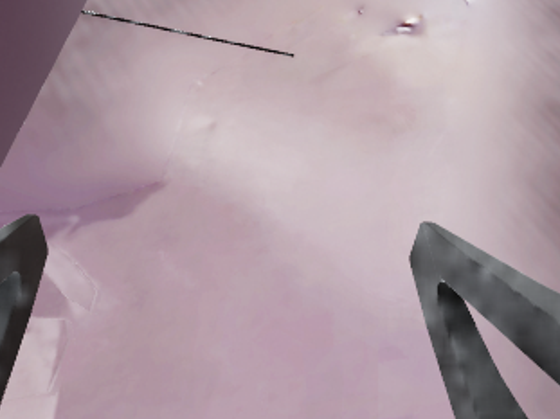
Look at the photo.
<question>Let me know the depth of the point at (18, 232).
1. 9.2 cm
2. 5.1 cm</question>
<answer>1. 9.2 cm</answer>
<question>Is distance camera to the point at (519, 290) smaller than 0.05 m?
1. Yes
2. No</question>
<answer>2. No</answer>
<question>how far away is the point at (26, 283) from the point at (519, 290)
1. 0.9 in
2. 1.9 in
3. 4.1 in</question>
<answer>3. 4.1 in</answer>
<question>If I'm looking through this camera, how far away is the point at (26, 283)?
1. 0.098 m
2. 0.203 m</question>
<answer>1. 0.098 m</answer>
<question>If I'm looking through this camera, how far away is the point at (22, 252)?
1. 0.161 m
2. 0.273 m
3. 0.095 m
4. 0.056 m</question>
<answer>3. 0.095 m</answer>
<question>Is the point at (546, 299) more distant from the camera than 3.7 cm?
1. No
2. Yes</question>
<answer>2. Yes</answer>
